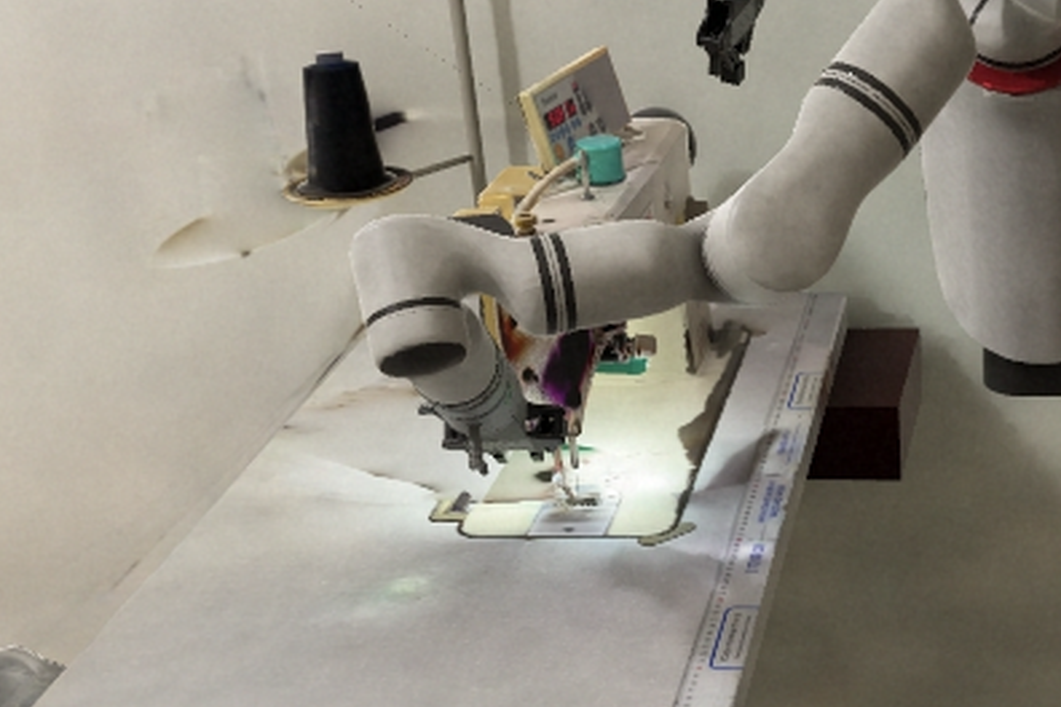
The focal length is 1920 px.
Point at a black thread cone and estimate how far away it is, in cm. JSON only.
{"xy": [330, 103], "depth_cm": 180.8}
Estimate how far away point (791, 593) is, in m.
2.181
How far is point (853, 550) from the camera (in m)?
2.142
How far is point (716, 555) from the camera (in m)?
1.471
